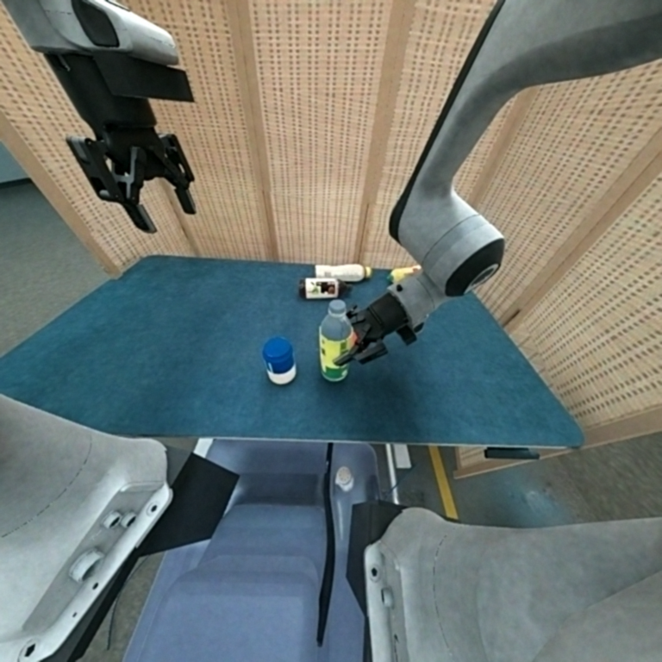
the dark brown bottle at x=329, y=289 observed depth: 68 centimeters
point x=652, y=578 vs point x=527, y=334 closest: point x=652, y=578
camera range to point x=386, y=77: 67 centimeters
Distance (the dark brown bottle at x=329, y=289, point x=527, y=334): 76 centimeters
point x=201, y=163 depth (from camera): 84 centimeters
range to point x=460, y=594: 15 centimeters
